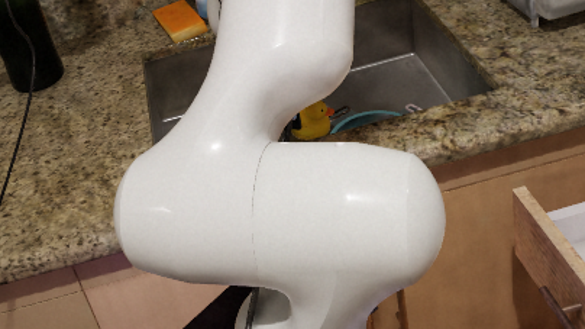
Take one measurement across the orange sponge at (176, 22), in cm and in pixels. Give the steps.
Physical span: about 7.2 cm
Edge pixels: (163, 29), (196, 13)
Span in pixels = sqrt((196 - 163)^2 + (29 - 13)^2) = 37 px
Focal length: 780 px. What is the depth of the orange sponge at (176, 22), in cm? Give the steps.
Distance = focal length * physical span / span in pixels = 780 * 7.2 / 37 = 151.8 cm
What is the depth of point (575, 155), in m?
1.160
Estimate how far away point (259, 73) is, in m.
0.581
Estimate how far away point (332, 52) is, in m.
0.595
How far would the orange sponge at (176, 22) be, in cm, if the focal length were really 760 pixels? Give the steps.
Distance = focal length * physical span / span in pixels = 760 * 7.2 / 37 = 147.9 cm
